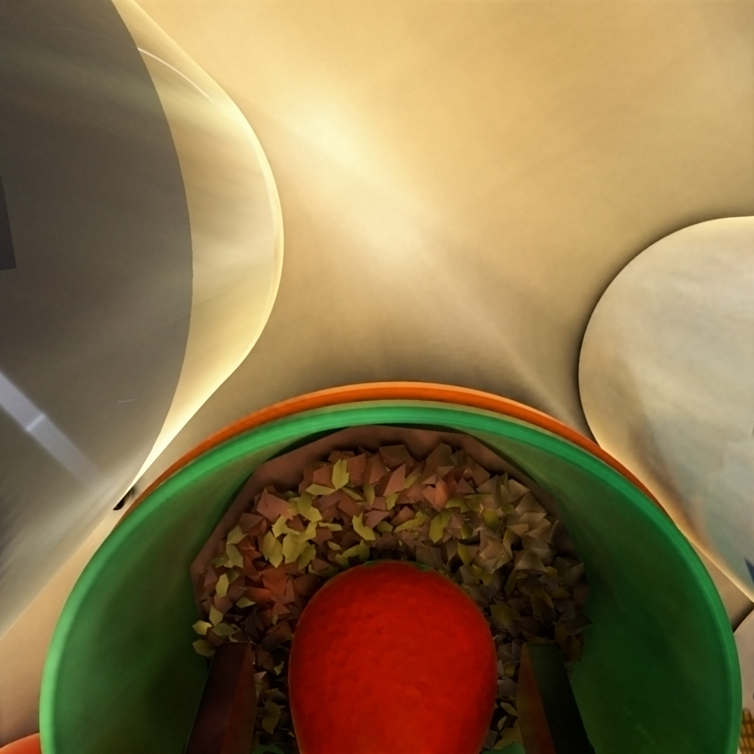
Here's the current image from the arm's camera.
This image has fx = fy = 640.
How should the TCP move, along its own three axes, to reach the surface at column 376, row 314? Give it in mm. 2 mm left; 57 mm up; 53 mm forward.
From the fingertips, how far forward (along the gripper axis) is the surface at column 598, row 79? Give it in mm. 65 mm.
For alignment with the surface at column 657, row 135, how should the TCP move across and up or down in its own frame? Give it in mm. 63 mm right; 97 mm up.
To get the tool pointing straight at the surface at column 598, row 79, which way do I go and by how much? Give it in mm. 48 mm right; 109 mm up.
